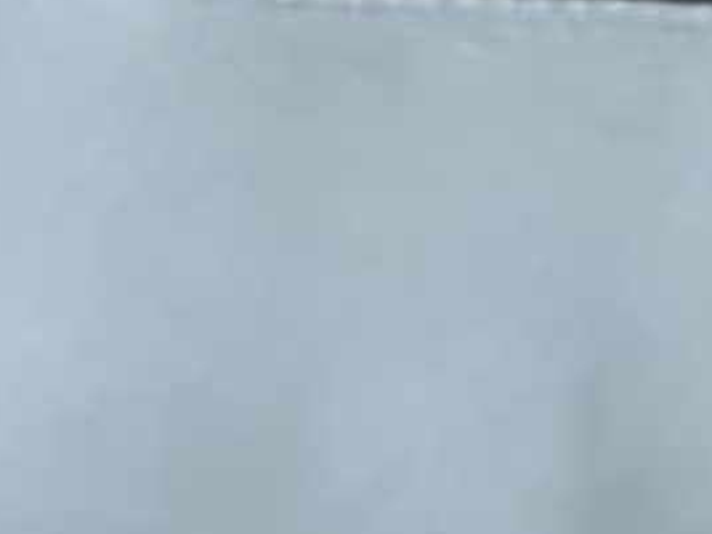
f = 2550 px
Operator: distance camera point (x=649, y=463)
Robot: That's 321 millimeters.
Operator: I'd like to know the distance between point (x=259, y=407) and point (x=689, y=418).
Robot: 55 millimeters or so.
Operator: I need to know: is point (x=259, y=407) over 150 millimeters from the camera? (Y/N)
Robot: Y
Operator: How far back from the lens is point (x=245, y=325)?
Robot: 336 millimeters from the camera.
